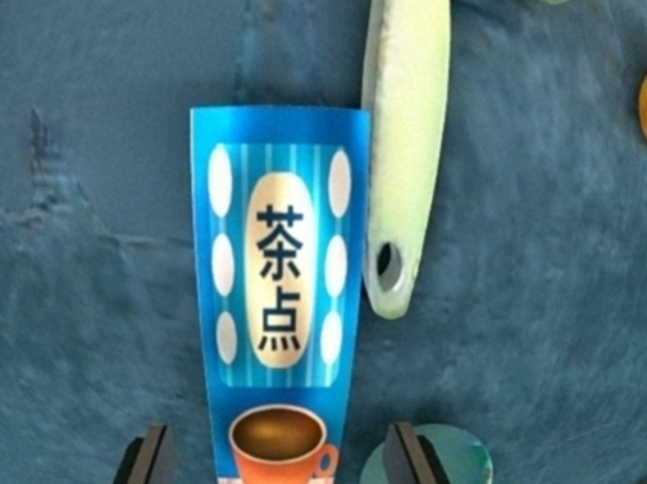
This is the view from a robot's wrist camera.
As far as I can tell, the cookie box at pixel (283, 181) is 103 mm from the camera.
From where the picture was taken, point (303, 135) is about 101 mm away.
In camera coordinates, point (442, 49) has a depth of 115 mm.
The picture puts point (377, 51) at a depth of 116 mm.
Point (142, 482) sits 81 mm from the camera.
